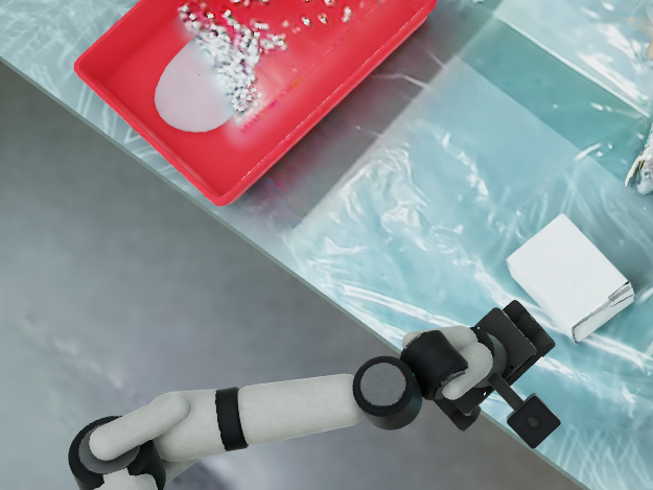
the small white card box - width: 0.12 meters.
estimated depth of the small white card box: 4.61 meters.
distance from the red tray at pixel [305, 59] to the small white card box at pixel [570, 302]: 0.45 meters.
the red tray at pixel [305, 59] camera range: 4.80 meters.
